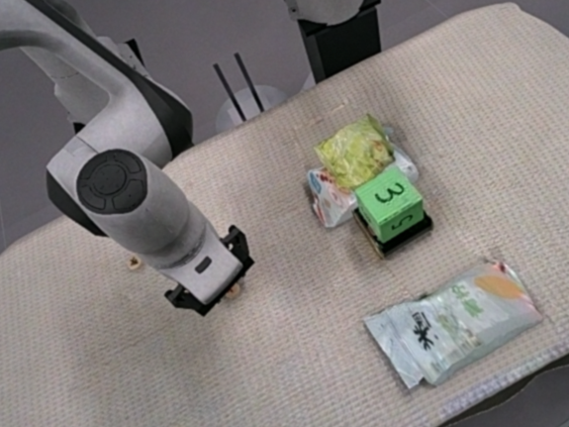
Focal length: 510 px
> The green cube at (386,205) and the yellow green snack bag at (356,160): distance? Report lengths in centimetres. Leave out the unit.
12.5
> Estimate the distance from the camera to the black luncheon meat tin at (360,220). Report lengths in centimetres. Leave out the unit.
77.6
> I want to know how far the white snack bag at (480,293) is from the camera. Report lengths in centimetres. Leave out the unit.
70.9
